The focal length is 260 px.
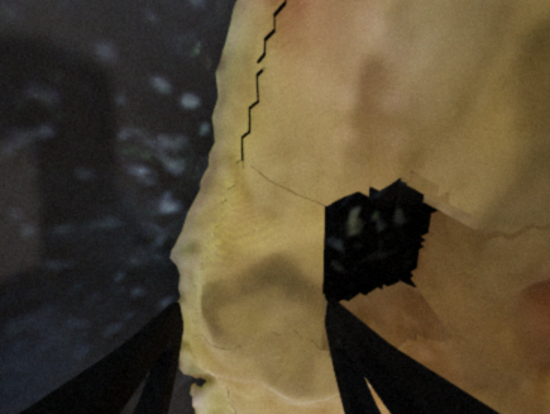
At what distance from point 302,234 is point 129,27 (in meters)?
0.091

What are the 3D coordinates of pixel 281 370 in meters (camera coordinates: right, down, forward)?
(0.001, 0.075, 0.114)

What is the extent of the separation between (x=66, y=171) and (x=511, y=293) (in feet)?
0.586

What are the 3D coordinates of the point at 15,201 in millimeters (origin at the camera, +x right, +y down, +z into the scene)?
(-91, -1, 79)

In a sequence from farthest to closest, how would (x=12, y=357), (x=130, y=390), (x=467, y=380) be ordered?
(x=467, y=380) > (x=12, y=357) > (x=130, y=390)

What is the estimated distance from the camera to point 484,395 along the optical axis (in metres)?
0.118

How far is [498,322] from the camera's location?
0.385 feet

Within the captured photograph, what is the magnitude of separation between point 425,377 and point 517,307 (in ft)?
0.301

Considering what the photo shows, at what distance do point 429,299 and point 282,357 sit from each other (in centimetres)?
8.3

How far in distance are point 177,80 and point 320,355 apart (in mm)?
123

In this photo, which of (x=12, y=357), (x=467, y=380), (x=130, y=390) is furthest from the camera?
(x=467, y=380)

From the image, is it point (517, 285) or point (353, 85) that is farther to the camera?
point (517, 285)

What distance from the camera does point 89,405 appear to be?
0.149 ft

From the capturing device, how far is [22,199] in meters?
0.080

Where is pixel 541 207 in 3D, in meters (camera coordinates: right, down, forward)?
(0.092, 0.001, 0.105)

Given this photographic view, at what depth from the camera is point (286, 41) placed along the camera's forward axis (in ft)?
0.298

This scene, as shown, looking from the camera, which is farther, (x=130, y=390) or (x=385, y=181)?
(x=385, y=181)

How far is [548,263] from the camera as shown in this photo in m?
0.114

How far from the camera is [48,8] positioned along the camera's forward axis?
0.225 feet

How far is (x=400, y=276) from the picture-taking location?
6.57 inches

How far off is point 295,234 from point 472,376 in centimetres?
9.4

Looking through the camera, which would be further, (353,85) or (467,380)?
(467,380)

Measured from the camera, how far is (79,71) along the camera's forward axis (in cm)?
7.8
